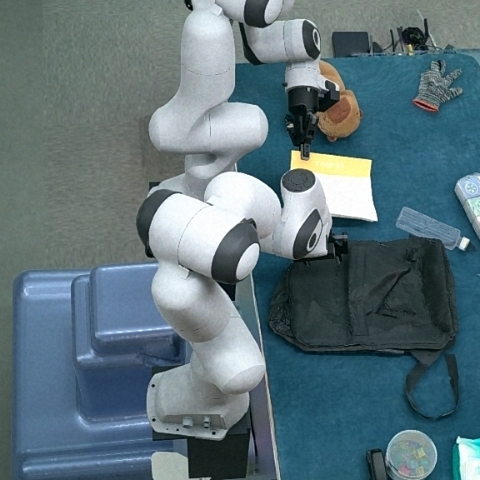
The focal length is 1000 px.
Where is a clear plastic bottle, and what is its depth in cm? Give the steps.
Position in the image: (452, 235)
Edge pixels: (398, 215), (460, 242)
Size in the image = √((460 - 398)² + (242 - 215)²) = 68 px
Actual size ≈ 16.7 cm
Distance from the camera = focal length × actual size / size in the image = 1000 × 16.7 / 68 = 245.6 cm
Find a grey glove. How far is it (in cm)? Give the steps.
Position in the image: (432, 81)
Edge pixels: (420, 77), (456, 95)
Size in the image = √((456 - 420)² + (95 - 77)²) = 40 px
Actual size ≈ 11.5 cm
Distance from the camera = focal length × actual size / size in the image = 1000 × 11.5 / 40 = 287.5 cm
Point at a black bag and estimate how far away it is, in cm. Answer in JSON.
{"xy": [362, 289], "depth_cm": 235.3}
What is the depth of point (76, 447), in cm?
248.2
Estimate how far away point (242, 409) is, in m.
2.195
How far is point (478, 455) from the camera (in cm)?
220.5
